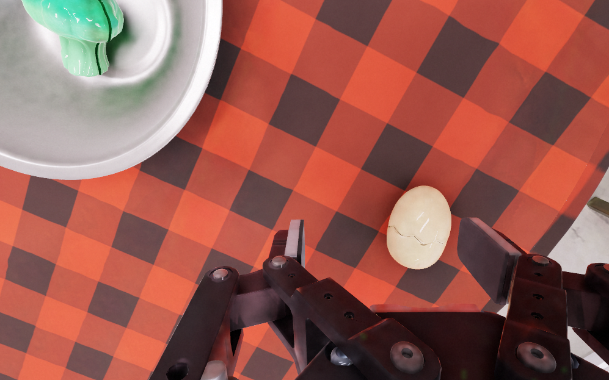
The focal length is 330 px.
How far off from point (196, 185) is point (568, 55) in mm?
292

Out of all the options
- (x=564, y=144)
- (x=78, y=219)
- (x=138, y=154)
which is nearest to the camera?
(x=138, y=154)

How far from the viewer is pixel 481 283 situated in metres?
0.138

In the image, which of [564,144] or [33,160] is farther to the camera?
[564,144]

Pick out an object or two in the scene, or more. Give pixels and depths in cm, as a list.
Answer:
- green broccoli toy (60, 16): 18.8 cm
- egg (409, 213): 23.5 cm

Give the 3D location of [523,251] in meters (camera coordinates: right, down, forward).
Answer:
(0.085, 0.024, 0.129)

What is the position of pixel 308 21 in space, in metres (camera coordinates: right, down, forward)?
(0.003, -0.119, 0.232)

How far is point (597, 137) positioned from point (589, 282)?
0.204 m

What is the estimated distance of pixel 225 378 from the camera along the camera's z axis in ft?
0.246

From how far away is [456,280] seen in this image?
0.955ft

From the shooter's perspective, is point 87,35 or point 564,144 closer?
point 87,35

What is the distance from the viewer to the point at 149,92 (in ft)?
0.794

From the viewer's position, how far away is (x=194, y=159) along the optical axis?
266 mm

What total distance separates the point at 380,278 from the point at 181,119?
0.212 metres

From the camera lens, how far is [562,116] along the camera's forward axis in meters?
0.245

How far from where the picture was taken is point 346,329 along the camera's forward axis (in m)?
0.079

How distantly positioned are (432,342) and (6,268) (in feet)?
1.258

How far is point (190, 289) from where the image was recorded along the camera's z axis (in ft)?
0.999
